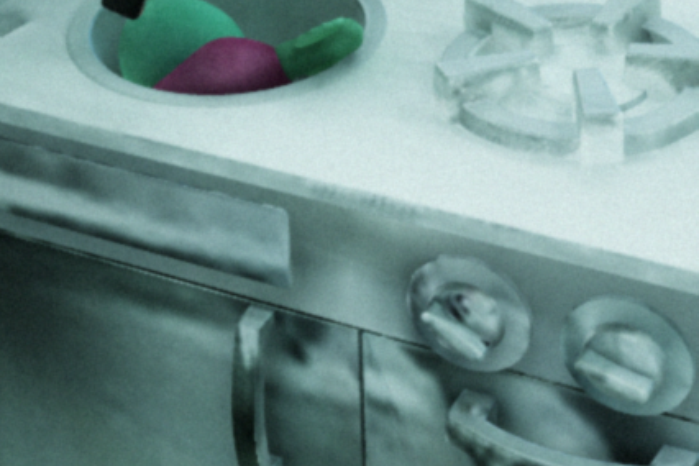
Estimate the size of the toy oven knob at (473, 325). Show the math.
True span ≈ 3.7 cm
Endpoints: (429, 296), (499, 342)
Span in pixels = sqrt((499 - 429)^2 + (342 - 296)^2) = 84 px
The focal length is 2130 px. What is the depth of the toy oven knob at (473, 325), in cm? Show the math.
Distance = focal length * true span / span in pixels = 2130 * 3.7 / 84 = 93.8 cm
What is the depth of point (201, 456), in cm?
109.6
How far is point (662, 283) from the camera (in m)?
0.890
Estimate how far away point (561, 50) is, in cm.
103.3
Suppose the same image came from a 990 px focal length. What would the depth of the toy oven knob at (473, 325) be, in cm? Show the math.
Distance = focal length * true span / span in pixels = 990 * 3.7 / 84 = 43.6 cm
